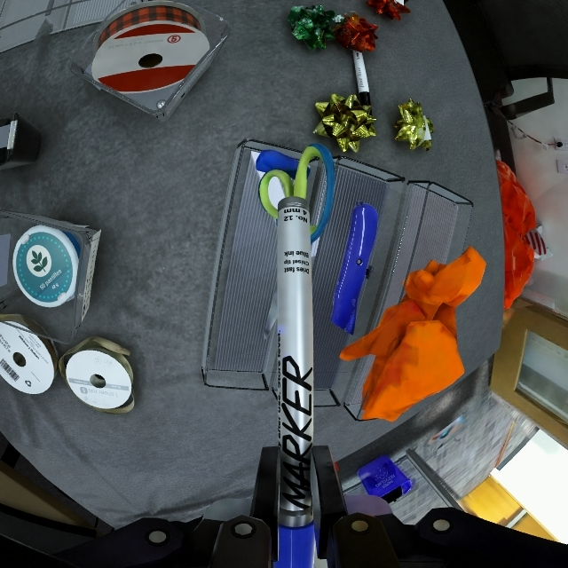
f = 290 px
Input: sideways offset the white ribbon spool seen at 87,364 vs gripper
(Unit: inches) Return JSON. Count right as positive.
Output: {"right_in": -8.7}
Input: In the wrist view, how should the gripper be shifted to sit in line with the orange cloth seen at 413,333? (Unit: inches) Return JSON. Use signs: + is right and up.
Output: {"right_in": 4.4, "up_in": 1.0}
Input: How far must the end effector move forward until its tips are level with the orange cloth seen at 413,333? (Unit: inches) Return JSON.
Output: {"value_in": 5.8}
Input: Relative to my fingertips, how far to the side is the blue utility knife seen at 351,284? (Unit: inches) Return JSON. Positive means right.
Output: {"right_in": 2.5}
